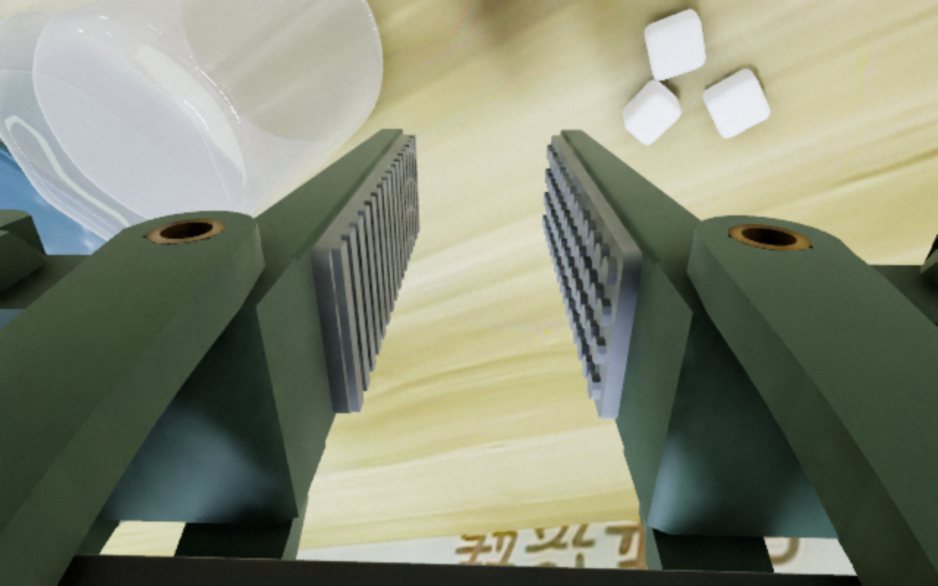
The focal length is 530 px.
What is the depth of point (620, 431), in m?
0.06
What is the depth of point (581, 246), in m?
0.07
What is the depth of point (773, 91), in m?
0.18
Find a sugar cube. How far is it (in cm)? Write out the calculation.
Location: (733, 106)
Edges: (724, 79), (748, 127)
Size in the image = sqrt((748 - 724)**2 + (127 - 79)**2) = 54 px
Real size ~ 1.8 cm
Distance = focal length * real size / size in the image = 530 * 1.8 / 54 = 17.7 cm
